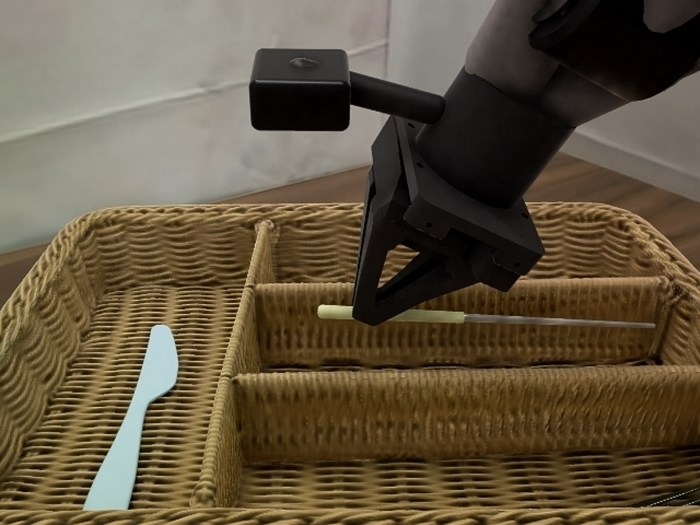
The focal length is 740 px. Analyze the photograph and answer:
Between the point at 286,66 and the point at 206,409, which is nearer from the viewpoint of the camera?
the point at 286,66

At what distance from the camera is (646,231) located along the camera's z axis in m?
0.49

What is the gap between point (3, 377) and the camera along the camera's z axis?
371mm

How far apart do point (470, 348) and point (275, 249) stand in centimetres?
15.9

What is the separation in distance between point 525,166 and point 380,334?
0.559 feet

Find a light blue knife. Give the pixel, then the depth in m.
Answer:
(156,370), 0.447 m

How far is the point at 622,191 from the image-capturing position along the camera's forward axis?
0.74 meters

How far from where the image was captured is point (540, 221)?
523mm

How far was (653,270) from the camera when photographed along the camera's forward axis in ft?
1.56

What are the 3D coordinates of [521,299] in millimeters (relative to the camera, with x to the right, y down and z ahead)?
(104, 22, 445)

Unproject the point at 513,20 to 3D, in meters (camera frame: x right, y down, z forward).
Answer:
(0.062, -0.092, 0.278)

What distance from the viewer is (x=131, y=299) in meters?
0.52

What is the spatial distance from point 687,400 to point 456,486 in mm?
127

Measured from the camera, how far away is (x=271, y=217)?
51.7 cm

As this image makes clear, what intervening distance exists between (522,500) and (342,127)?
20.4 centimetres

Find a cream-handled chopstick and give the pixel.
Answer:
(458, 318)

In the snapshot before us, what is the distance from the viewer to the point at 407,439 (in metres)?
0.38

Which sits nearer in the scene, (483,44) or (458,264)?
(483,44)

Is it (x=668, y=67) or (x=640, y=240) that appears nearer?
(x=668, y=67)
